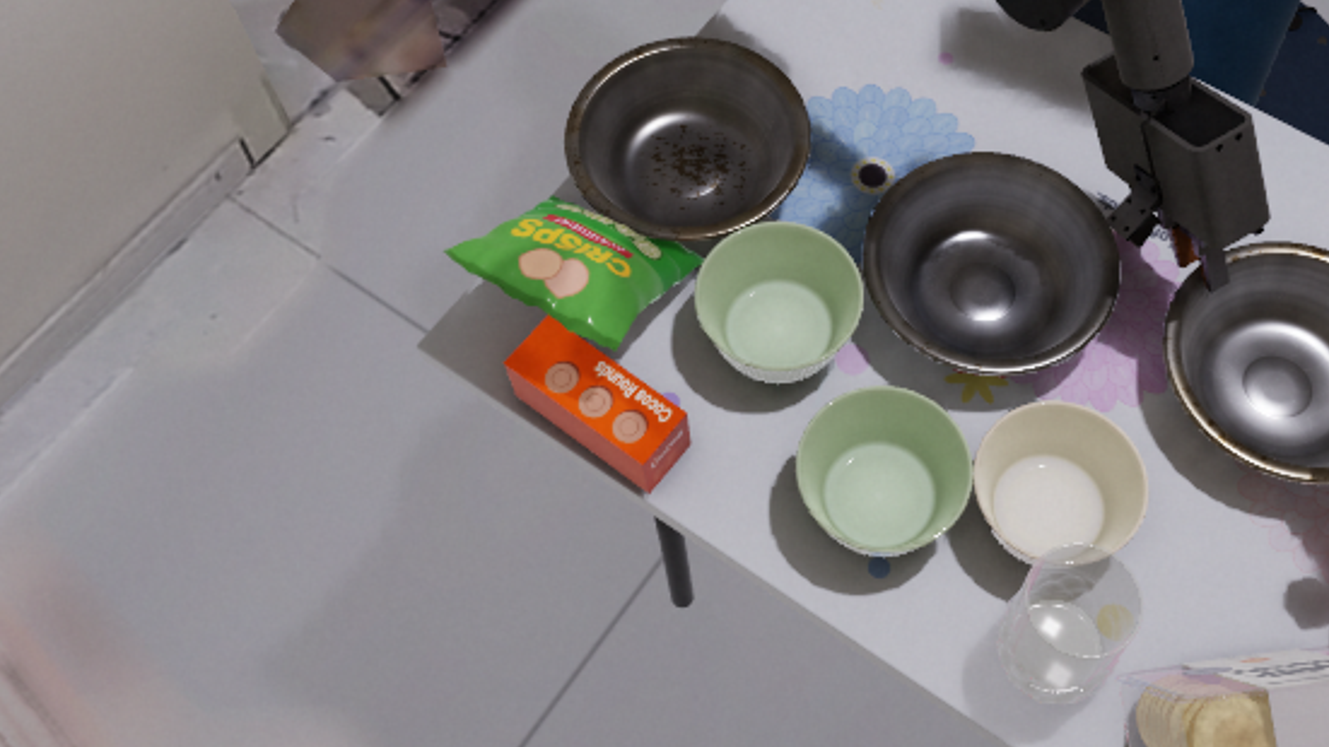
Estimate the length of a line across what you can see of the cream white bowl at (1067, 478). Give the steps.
Real size ≈ 11.3 cm
Endpoints: (974, 489), (1145, 468)
Size in pixels = √((1145 − 974)² + (489 − 468)²) = 172 px
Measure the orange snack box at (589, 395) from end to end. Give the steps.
Real size ≈ 13.6 cm
Endpoints: (520, 344), (677, 460)
Size in pixels = √((677 − 520)² + (460 − 344)²) = 195 px
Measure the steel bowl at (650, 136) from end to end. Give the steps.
Real size ≈ 18.7 cm
Endpoints: (565, 138), (812, 138)
Size in pixels = 812 − 565 = 247 px
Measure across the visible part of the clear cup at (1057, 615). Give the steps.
Real size ≈ 6.9 cm
Endpoints: (1017, 590), (1118, 655)
Size in pixels = √((1118 − 1017)² + (655 − 590)²) = 120 px
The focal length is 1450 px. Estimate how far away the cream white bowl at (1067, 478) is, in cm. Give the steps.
Depth = focal length × real size ÷ size in pixels = 1450 × 11.3 ÷ 172 = 95.3 cm
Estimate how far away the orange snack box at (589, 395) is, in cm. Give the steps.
Depth = focal length × real size ÷ size in pixels = 1450 × 13.6 ÷ 195 = 101.1 cm
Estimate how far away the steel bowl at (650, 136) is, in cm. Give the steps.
Depth = focal length × real size ÷ size in pixels = 1450 × 18.7 ÷ 247 = 109.8 cm
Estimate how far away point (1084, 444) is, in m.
1.00
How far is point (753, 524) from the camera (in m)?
1.00
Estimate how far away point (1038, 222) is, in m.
1.10
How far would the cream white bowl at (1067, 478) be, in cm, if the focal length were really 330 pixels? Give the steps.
Depth = focal length × real size ÷ size in pixels = 330 × 11.3 ÷ 172 = 21.7 cm
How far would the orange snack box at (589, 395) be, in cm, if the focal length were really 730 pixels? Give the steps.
Depth = focal length × real size ÷ size in pixels = 730 × 13.6 ÷ 195 = 50.9 cm
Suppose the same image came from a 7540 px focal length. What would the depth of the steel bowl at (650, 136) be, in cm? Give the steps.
Depth = focal length × real size ÷ size in pixels = 7540 × 18.7 ÷ 247 = 570.8 cm
